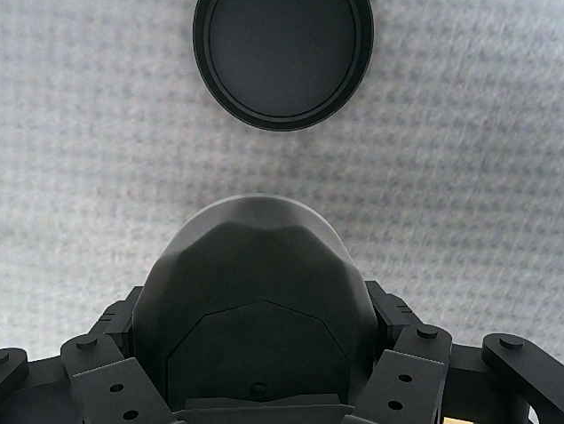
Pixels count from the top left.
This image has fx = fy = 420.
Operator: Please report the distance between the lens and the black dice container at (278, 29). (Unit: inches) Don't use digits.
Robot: eight inches
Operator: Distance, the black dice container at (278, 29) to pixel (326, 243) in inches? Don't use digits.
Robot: five inches
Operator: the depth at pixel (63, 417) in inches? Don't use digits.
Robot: four inches
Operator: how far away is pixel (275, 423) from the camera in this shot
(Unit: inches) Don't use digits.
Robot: three inches
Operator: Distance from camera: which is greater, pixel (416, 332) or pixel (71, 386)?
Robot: pixel (416, 332)
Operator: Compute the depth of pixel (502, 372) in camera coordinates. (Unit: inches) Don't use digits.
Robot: four inches
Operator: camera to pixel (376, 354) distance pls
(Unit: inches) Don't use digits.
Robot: five inches
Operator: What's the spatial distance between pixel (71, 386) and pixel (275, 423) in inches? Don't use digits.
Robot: two inches
